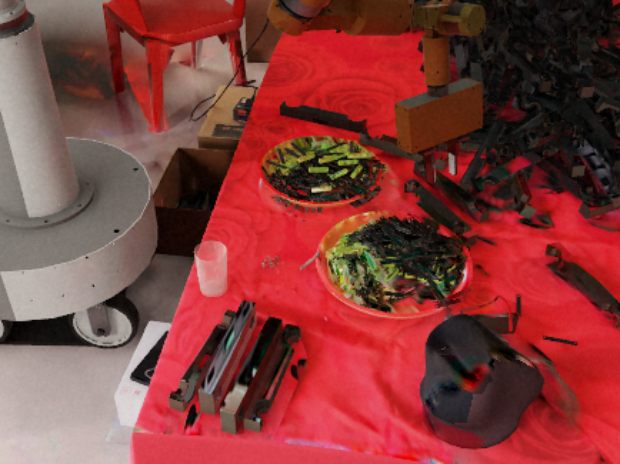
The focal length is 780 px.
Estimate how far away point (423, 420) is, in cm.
112.0
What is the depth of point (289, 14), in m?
1.03
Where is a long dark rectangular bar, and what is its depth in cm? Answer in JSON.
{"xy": [243, 396], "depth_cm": 109.7}
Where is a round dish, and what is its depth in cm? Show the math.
Position in the image: (355, 257)
Opposite edges: (315, 264), (472, 264)
Span in the image = 472 - 315 = 157 px
Real span: about 26.7 cm
Distance from the camera = focal length * real span / span in the image = 780 * 26.7 / 157 = 132.6 cm
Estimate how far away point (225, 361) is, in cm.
114.6
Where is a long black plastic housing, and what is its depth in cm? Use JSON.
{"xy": [319, 116], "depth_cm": 172.1}
